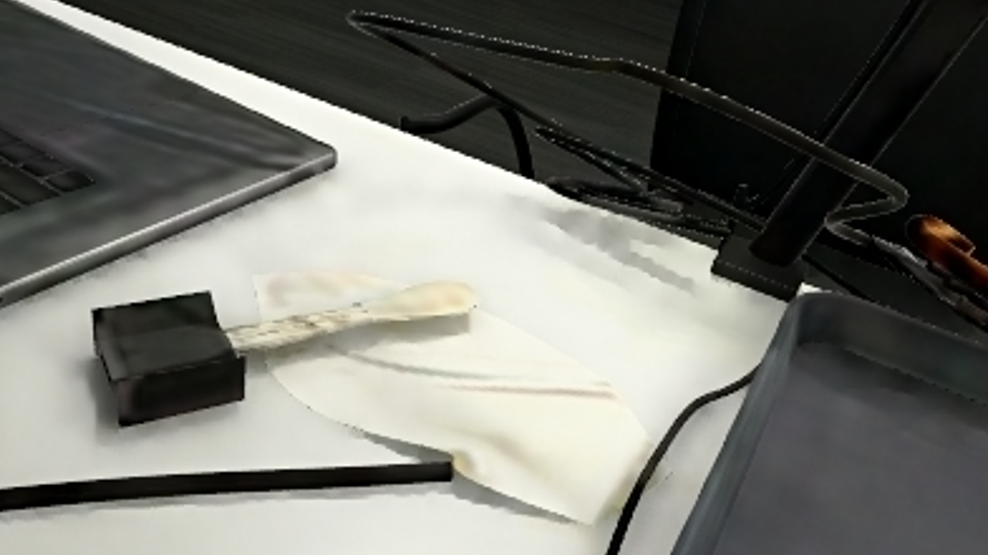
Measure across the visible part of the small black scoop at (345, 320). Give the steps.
True size ≈ 15.1 cm
Edge pixels: (106, 368), (476, 294)
Size in the image = √((476 - 106)² + (368 - 294)²) = 377 px
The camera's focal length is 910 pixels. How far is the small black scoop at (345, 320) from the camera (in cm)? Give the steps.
Distance = focal length · true size / size in the image = 910 · 15.1 / 377 = 36.4 cm
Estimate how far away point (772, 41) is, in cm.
89.8
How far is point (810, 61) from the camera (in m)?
0.89
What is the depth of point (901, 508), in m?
0.34
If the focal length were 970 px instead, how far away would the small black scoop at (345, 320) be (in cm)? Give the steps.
Distance = focal length · true size / size in the image = 970 · 15.1 / 377 = 38.9 cm
